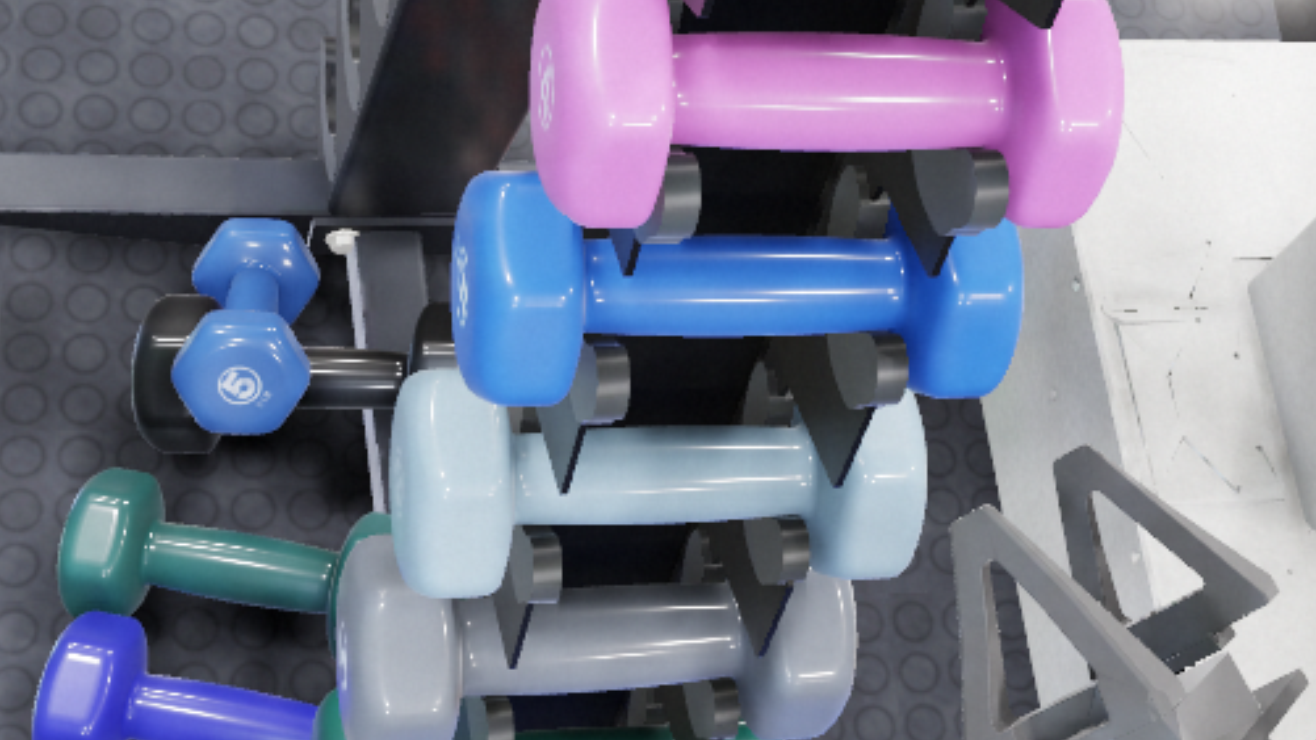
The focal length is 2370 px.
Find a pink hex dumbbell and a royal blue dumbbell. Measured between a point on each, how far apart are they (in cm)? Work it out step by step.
Pink hex dumbbell: at (605, 43), depth ≈ 61.1 cm
Royal blue dumbbell: at (93, 738), depth ≈ 129.1 cm
Difference in the image plane ≈ 48.3 cm
Depth difference = 129.1 - 61.1 = 68.0 cm
Distance = √(difference in the image plane² + depth difference²) = √(48.3² + 68.0²) = 83.4 cm
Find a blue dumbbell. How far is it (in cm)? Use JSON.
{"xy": [245, 366], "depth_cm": 134.5}
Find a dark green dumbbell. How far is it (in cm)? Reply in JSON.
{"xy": [119, 536], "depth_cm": 134.0}
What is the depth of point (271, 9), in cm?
162.1
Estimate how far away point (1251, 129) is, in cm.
150.1
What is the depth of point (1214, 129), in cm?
149.2
